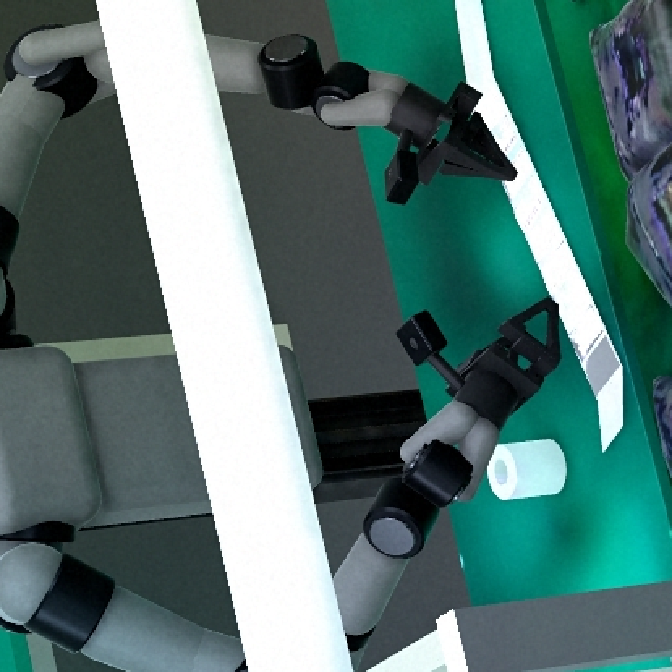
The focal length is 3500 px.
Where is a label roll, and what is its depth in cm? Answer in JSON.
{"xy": [520, 475], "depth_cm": 361.6}
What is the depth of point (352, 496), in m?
4.12
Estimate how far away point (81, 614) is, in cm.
356.0
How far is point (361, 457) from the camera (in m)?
4.03
